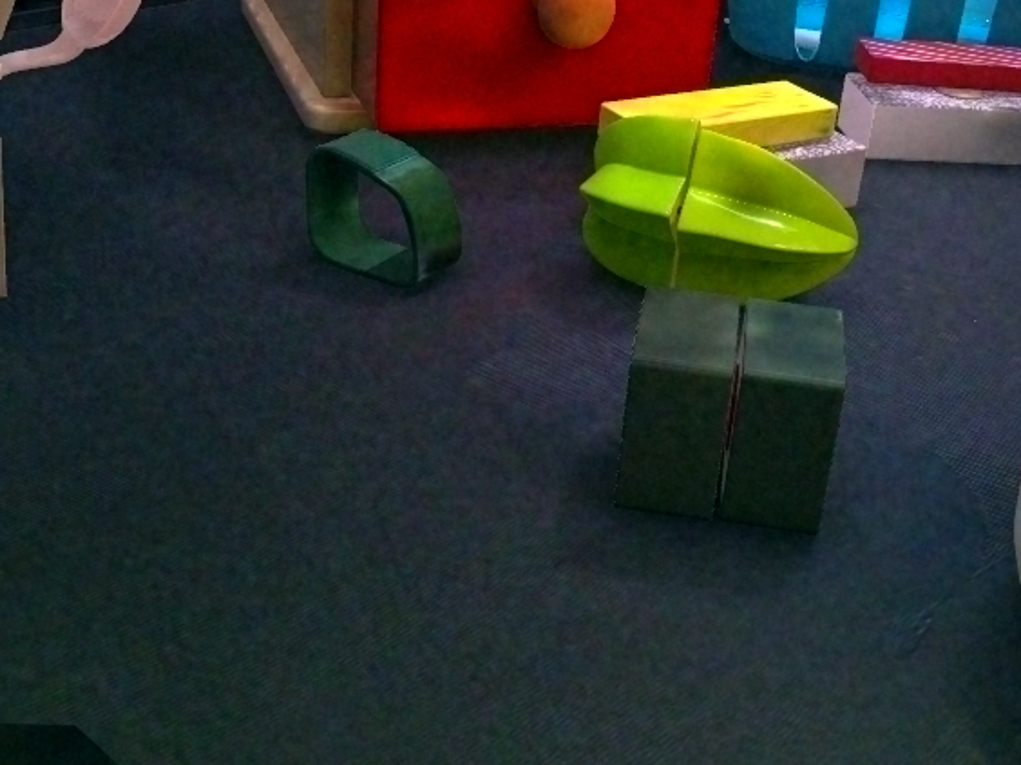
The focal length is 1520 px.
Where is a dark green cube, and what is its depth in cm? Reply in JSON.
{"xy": [791, 355], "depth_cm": 31.4}
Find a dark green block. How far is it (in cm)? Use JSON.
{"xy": [670, 407], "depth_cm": 31.1}
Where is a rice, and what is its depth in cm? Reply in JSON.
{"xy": [935, 118], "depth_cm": 53.2}
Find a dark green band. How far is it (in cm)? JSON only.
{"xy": [370, 151], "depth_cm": 41.1}
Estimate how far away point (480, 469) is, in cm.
33.5
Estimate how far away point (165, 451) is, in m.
0.330
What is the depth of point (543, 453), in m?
0.343
